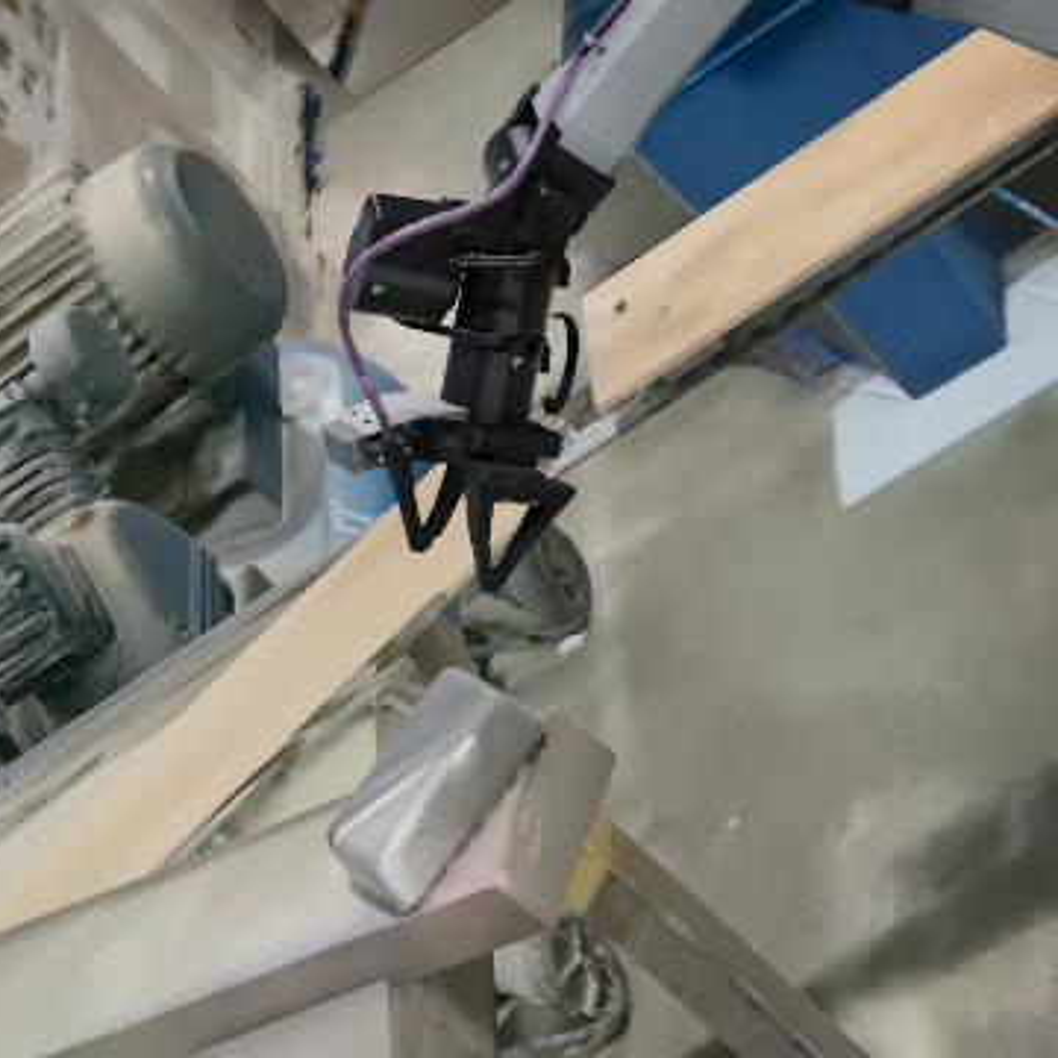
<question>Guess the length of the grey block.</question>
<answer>I'd put the grey block at 0.15 m.</answer>
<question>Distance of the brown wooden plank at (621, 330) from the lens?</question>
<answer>Looks like 4.15 m.</answer>
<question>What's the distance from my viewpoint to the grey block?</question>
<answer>It's about 3.73 m away.</answer>
